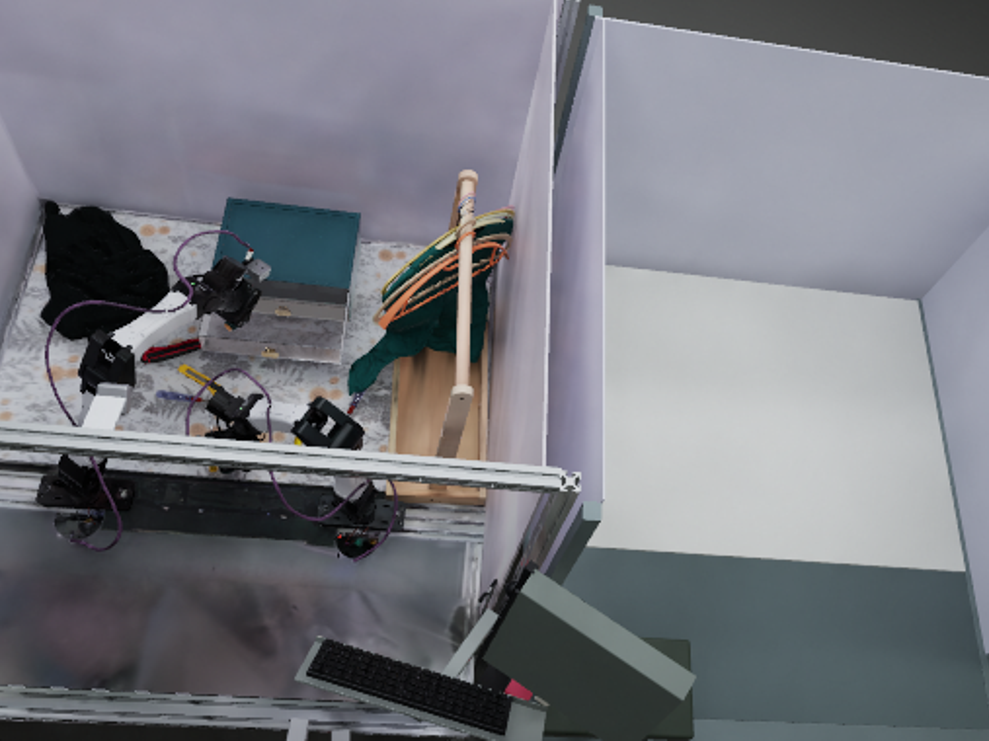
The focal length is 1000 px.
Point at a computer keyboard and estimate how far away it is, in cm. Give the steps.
Location: (439, 697)
Edges: (316, 657), (508, 716)
Span in pixels = √((508 − 316)² + (716 − 657)²) = 201 px
Actual span ≈ 36.6 cm
Distance from the camera = focal length × actual span / span in pixels = 1000 × 36.6 / 201 = 182.1 cm
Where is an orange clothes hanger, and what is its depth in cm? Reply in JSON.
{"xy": [404, 299], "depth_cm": 212.6}
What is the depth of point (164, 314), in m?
2.076
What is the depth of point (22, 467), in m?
2.285
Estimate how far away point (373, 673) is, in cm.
181.9
